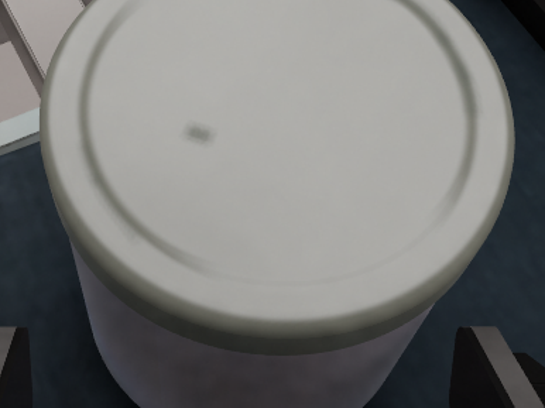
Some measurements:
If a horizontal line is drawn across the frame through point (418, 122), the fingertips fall below it.
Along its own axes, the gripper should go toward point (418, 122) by 35 millimeters to the right and 48 millimeters up.
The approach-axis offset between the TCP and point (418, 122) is 7 millimeters.
